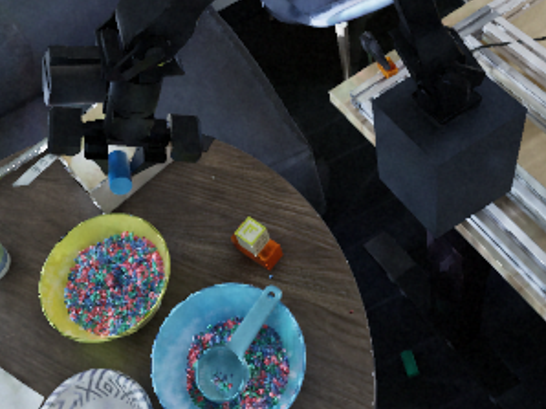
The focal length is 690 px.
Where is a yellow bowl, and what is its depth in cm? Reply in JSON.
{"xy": [54, 294], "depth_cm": 90.1}
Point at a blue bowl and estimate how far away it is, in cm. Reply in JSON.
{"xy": [231, 303], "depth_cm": 82.8}
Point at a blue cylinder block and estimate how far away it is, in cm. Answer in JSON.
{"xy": [120, 167], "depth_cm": 88.5}
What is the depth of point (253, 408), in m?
0.780
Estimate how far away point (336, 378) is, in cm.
78.8
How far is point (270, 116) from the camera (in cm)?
184.4
